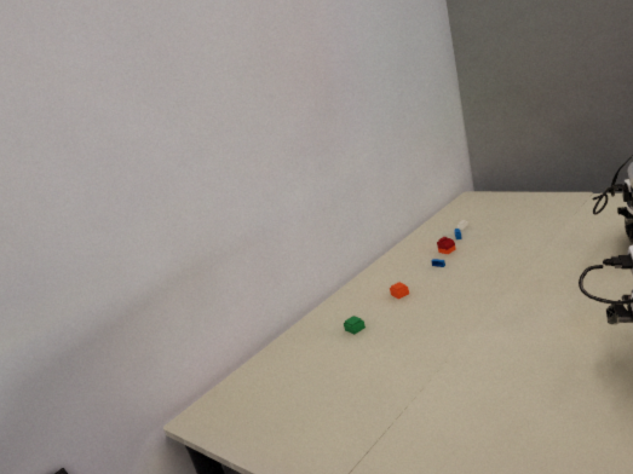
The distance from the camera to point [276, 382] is 1.11 m.
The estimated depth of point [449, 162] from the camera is 1.77 m.
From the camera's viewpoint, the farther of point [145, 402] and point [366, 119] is point [366, 119].
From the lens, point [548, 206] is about 1.57 m away.
